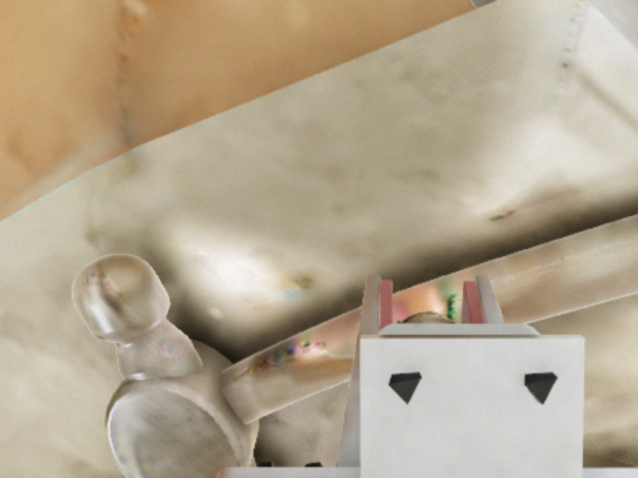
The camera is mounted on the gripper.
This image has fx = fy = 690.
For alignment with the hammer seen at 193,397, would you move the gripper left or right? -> left
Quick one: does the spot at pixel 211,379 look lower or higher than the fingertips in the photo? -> lower
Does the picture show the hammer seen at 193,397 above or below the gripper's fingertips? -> below
